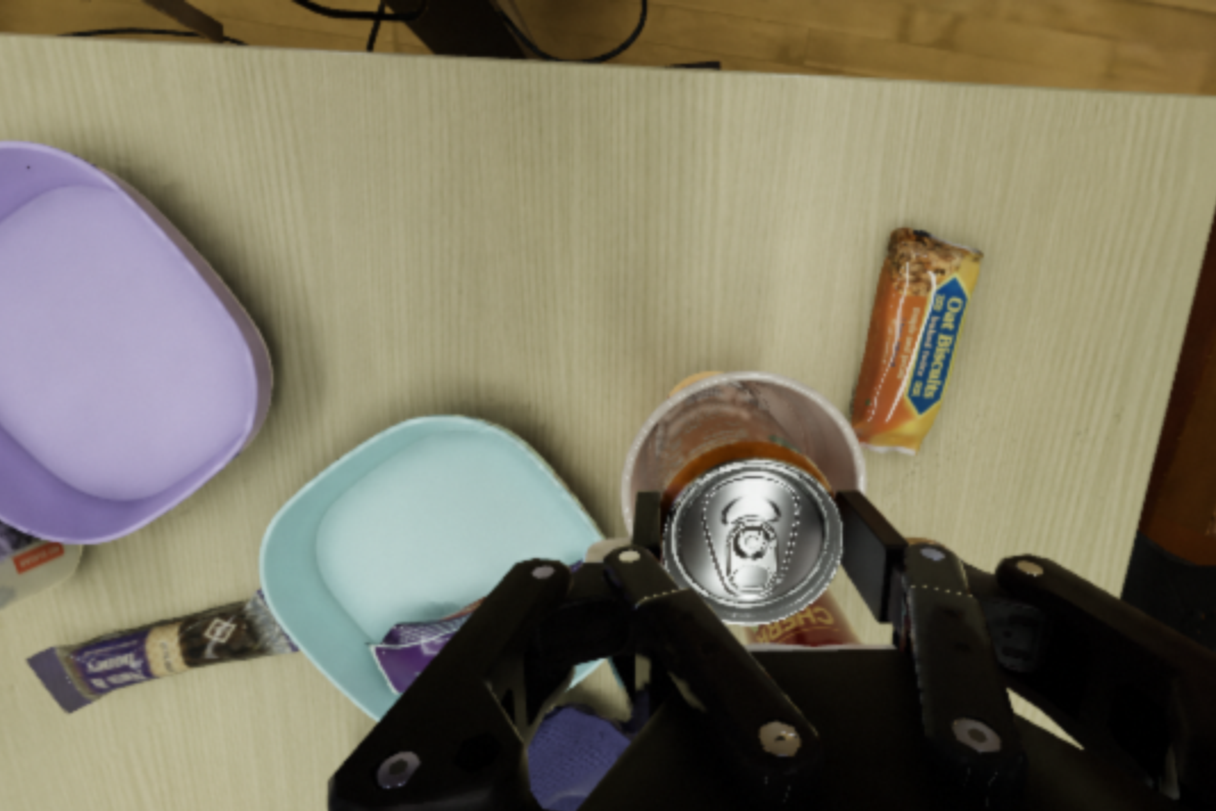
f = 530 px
Prompt: How much distance separates the camera from the orange granola bar at [902, 345]? Measure in millimeters. Return JSON.
Response: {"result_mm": 283}

Prompt: Check the length of the orange granola bar at [902, 345]. Measure in millimeters. Return JSON.
Response: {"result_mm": 120}

Prompt: please estimate depth for the purple container at [140, 340]
Measure in millimeters. Return JSON.
Response: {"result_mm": 292}

